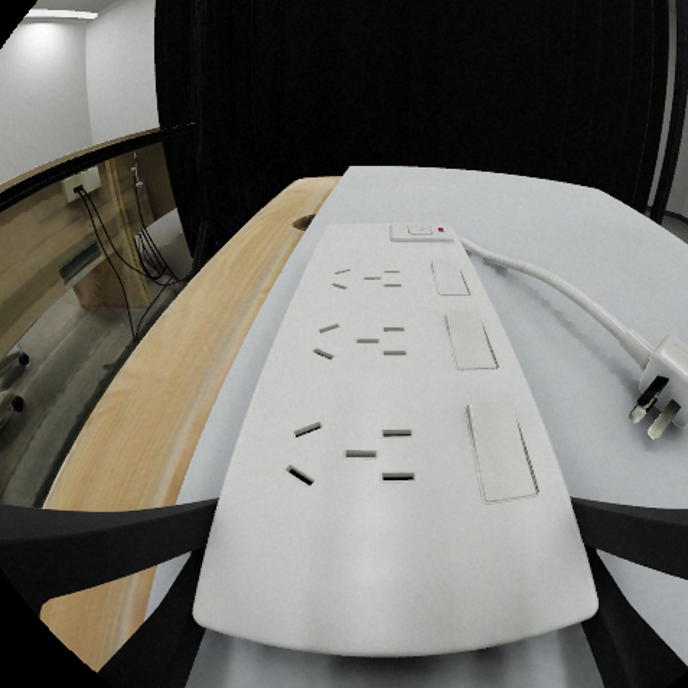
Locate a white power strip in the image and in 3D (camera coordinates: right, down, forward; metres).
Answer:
(406, 348), at (0.021, 0.002, 0.107)

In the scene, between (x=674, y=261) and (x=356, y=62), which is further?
(x=356, y=62)

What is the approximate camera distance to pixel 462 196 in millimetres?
341

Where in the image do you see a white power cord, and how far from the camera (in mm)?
[675,372], 76 mm

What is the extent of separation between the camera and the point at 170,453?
0.129 meters

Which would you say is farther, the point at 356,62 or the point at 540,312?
the point at 356,62

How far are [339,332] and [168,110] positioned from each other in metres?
1.318

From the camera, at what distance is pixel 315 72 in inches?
39.08

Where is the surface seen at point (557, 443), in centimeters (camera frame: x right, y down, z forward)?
(7.7, 4.0, 9.8)

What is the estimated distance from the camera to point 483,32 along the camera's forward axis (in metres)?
0.762

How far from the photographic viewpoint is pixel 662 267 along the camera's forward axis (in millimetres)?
194

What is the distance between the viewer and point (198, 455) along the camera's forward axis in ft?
0.359

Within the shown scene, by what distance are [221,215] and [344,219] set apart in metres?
1.122

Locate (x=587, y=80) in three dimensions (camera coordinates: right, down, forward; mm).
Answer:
(1047, -1162, 772)

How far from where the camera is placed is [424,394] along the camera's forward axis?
0.297 ft

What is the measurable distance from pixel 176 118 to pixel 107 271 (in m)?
0.759

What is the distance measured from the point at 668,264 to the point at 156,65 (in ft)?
4.761

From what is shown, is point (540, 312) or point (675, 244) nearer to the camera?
point (540, 312)

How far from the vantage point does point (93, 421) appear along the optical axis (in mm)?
141
